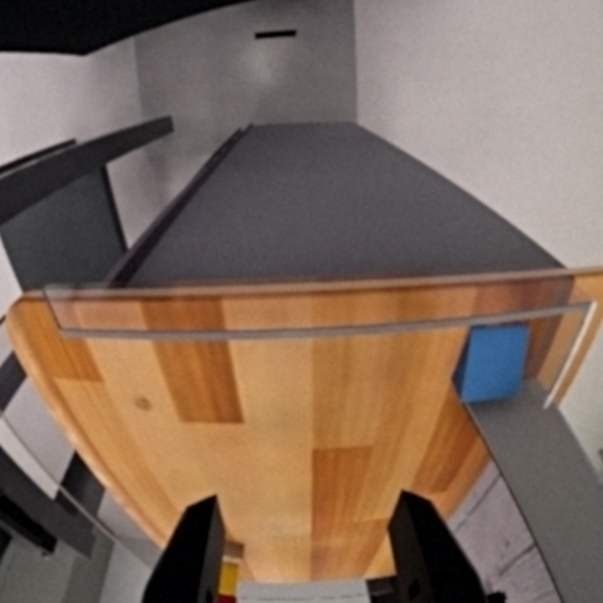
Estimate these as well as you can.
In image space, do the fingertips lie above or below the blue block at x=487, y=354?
Below

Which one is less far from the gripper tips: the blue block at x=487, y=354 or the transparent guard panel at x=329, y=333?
The transparent guard panel

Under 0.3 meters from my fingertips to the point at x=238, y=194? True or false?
True

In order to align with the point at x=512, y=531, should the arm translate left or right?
Right

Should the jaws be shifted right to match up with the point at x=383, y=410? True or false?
True

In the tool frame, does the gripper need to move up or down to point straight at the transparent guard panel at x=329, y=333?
Up

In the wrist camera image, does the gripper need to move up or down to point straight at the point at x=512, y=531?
Down

